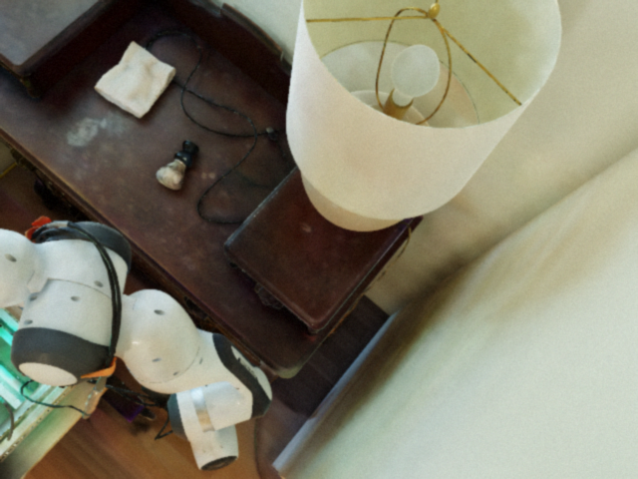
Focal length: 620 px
Q1. Where along the depth axis is the black handled shaving brush at (x=168, y=177), counting from the camera?
A1. About 125 centimetres

Q2. Please report the distance between the lens and the white towel at (x=134, y=87).
A2. About 131 centimetres

Q3. Give the depth of the cream lamp at (x=505, y=55) relative to the camera.
A3. About 81 centimetres

Q4. does the black cable at (x=273, y=135) sit further than 200 centimetres away from the lens
True or false?
A4. False

